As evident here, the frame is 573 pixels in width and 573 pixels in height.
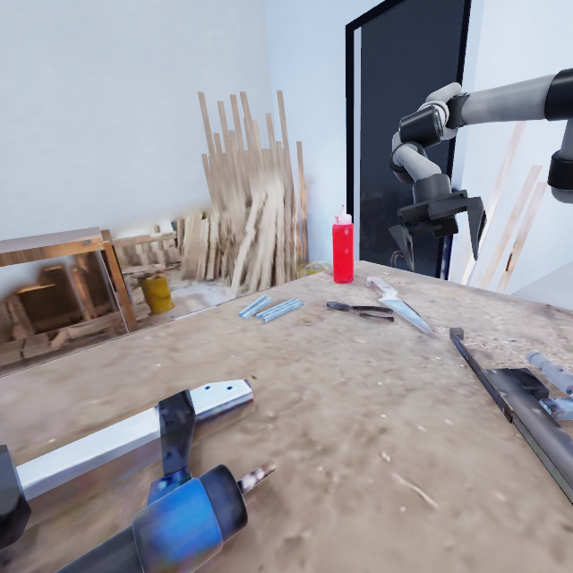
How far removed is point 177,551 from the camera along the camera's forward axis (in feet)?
0.733

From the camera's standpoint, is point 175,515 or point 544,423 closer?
point 175,515

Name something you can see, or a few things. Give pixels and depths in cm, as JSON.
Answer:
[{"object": "blue nail gun", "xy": [189, 526], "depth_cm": 23.2}, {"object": "black handled pliers", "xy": [340, 306], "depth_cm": 67.6}, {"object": "red glue bottle", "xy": [340, 235], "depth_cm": 77.8}, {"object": "knife", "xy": [410, 314], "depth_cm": 62.1}]

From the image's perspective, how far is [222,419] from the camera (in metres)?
0.388

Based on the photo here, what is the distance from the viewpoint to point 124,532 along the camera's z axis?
23.3 cm

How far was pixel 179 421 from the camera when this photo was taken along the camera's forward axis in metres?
0.358

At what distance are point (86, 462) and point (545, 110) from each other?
3.072 ft

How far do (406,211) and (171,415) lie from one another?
46.4cm

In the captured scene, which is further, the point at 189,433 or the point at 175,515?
the point at 189,433

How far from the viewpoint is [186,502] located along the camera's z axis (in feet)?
0.800

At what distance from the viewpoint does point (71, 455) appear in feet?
1.089

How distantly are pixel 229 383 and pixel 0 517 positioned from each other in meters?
0.243

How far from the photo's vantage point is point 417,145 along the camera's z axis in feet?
1.664

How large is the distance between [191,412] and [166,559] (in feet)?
0.525

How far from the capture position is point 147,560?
0.706ft

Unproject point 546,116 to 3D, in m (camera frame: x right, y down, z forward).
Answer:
(0.517, -0.337, 0.594)

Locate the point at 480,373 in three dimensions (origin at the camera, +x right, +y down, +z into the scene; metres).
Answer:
(0.279, 0.126, 0.429)

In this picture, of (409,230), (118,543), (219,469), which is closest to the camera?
(118,543)
